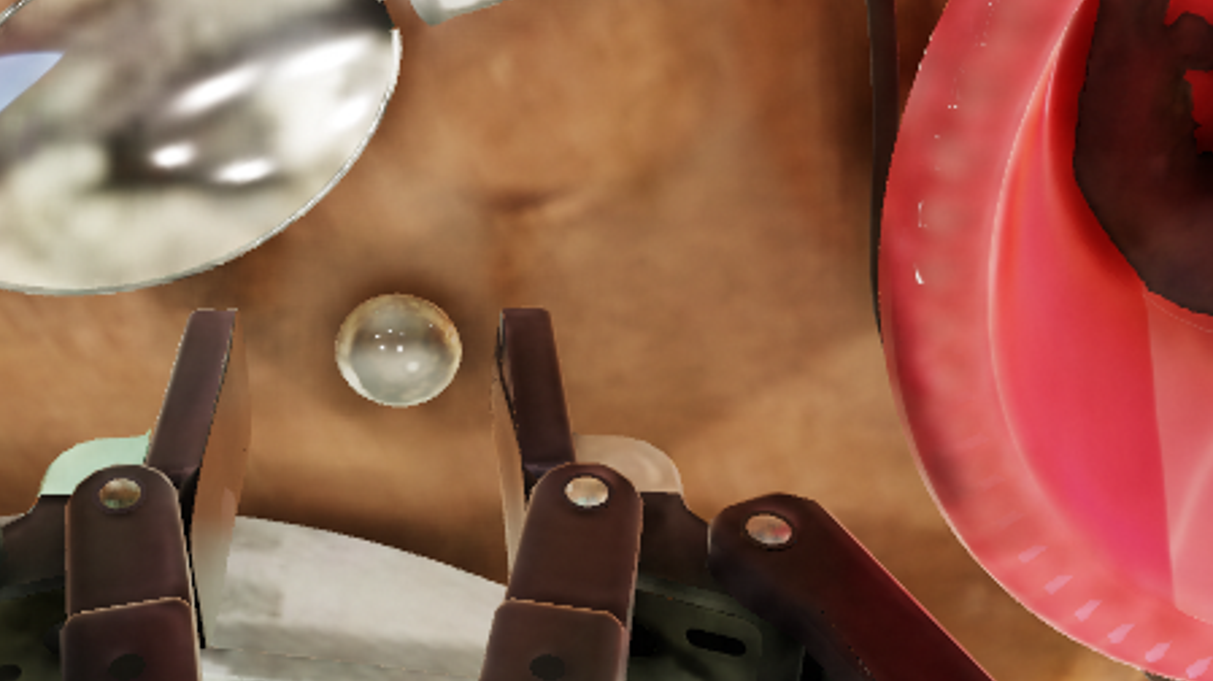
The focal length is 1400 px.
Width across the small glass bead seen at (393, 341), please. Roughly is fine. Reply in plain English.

I'd estimate 2 centimeters.

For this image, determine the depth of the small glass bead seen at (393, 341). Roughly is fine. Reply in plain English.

20 centimeters from the camera.

